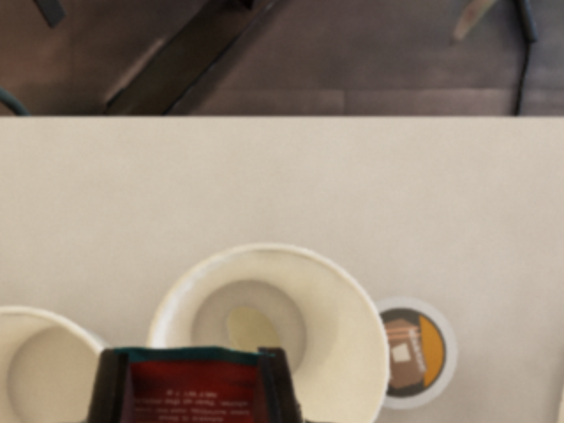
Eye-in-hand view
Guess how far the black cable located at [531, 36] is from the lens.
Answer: 130.2 cm
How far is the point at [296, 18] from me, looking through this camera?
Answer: 128.9 cm
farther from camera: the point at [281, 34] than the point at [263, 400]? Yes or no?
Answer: yes
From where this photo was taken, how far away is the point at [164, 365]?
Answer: 16.2 cm
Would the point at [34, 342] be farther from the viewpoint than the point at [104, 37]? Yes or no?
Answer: no
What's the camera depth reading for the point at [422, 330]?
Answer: 34.6 cm
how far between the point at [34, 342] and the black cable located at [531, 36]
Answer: 113.0 cm
